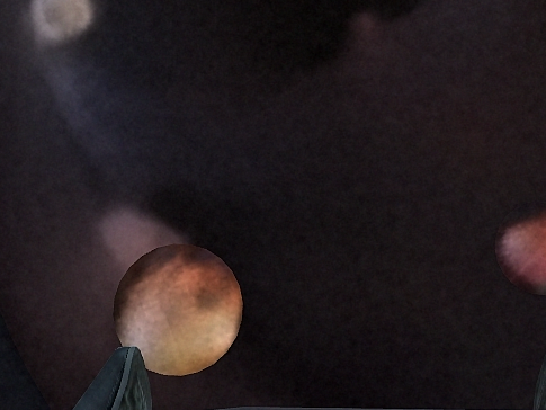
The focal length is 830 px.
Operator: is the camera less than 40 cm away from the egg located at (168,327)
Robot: yes
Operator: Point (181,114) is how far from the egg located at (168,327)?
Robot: about 5.5 cm
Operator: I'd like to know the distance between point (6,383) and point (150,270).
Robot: about 4.2 cm
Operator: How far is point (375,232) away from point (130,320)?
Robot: about 6.5 cm
